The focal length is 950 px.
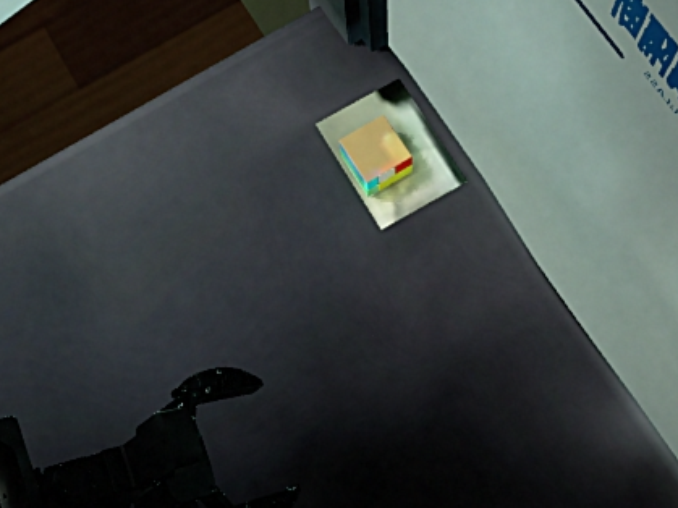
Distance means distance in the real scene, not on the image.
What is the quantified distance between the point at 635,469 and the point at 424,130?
49.1 cm

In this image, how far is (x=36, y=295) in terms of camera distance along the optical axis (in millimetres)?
1223

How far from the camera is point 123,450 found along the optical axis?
2.648 ft

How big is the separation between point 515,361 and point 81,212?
1.949ft

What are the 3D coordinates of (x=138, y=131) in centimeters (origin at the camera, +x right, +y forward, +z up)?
(-27.2, 128.6, 16.6)

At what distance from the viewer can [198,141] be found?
1.277 meters

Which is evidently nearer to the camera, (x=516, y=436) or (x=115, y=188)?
(x=516, y=436)

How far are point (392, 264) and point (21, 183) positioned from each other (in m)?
0.512

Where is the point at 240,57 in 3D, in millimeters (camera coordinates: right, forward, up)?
(-136, 1312, 270)

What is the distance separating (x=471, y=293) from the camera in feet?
3.901

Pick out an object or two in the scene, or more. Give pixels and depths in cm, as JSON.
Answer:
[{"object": "flat whitish rectangle", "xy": [410, 128], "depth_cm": 124.0}]

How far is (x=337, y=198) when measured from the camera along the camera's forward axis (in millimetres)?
1222

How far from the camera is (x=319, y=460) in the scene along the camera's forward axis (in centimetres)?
113.8

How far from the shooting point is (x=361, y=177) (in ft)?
3.880

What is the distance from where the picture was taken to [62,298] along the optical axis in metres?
1.220

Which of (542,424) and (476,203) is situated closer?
(542,424)

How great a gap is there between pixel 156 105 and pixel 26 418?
448 millimetres
